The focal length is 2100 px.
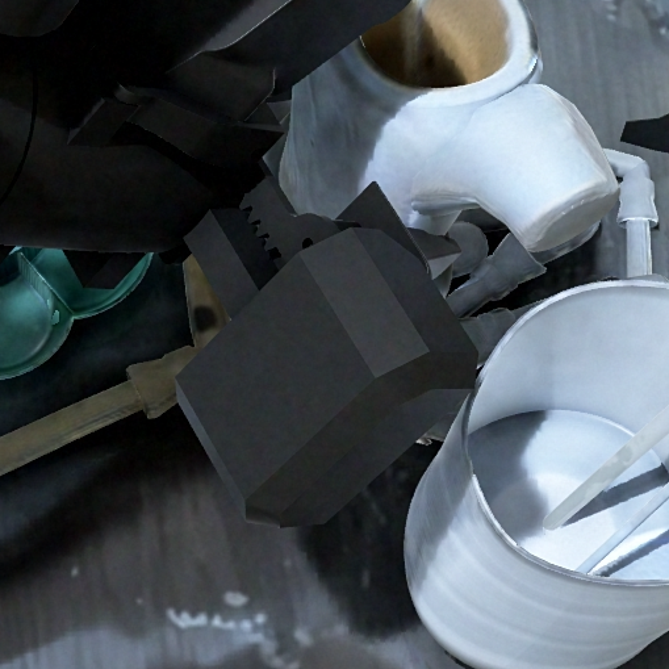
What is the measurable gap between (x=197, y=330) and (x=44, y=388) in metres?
0.050

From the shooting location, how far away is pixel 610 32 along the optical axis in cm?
69.1

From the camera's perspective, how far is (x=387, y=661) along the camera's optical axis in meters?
0.594

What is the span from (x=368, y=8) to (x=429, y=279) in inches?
2.35

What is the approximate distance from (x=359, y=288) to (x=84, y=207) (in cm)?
6.0

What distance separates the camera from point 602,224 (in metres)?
0.658

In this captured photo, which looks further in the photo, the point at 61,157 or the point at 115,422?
the point at 115,422

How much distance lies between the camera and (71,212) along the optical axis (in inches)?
17.09

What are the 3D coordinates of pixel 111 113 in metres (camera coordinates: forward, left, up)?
(0.419, 0.045, 0.044)

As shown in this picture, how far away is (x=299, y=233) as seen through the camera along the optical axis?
45.8 cm

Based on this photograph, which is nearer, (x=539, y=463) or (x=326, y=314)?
(x=326, y=314)

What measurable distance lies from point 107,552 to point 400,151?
0.175 meters

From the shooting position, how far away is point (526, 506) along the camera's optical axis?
1.926ft

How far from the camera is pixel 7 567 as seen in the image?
605 millimetres

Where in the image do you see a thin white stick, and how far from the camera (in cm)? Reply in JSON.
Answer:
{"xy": [661, 421], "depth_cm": 54.3}

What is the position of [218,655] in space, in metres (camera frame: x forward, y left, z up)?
(0.594, 0.033, -0.091)

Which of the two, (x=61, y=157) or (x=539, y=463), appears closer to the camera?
(x=61, y=157)

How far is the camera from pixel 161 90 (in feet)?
1.399
